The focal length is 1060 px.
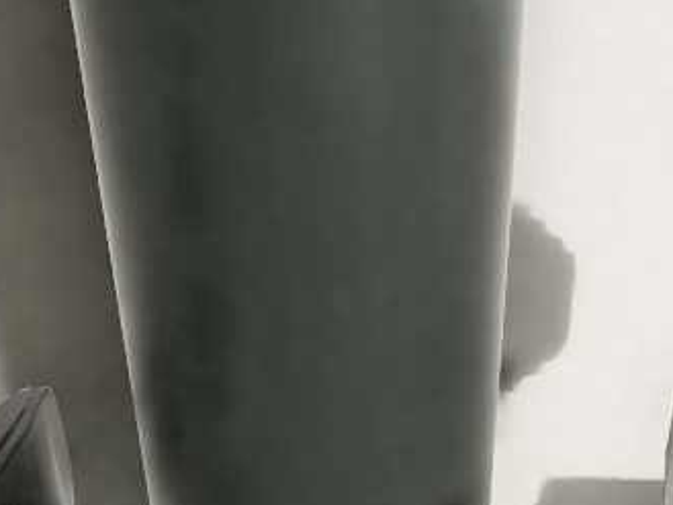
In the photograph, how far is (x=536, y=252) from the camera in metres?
0.113

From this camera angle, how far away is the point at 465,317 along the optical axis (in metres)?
0.081

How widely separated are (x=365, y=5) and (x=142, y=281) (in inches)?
1.13

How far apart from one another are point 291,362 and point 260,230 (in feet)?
0.037

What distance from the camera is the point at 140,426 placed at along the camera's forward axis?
0.307 feet

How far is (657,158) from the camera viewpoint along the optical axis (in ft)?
0.348

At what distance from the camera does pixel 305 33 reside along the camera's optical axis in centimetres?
6.2

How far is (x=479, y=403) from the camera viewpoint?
0.089 meters

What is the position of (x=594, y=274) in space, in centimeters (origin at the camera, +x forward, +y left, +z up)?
(11.4, -2.8, -0.2)

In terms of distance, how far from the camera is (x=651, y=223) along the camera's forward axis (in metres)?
0.111

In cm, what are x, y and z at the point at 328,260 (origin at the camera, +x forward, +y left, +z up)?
(7.2, 0.1, -0.1)

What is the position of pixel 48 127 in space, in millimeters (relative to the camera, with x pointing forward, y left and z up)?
(103, 28, 12)

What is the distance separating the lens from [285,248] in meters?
0.071

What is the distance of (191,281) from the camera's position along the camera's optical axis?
0.075m

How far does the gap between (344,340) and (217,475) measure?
0.059ft

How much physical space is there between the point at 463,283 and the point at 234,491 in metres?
0.025

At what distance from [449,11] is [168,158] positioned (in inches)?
0.81
